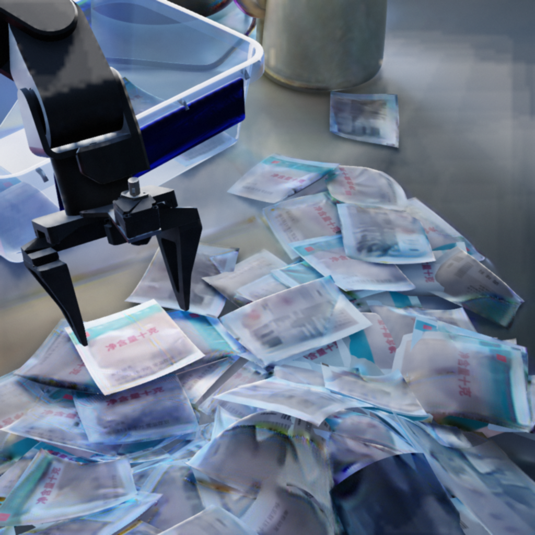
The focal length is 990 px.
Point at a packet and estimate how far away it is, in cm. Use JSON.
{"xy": [369, 127], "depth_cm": 112.6}
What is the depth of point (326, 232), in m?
0.96
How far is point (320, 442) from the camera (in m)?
0.67
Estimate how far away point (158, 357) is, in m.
0.79
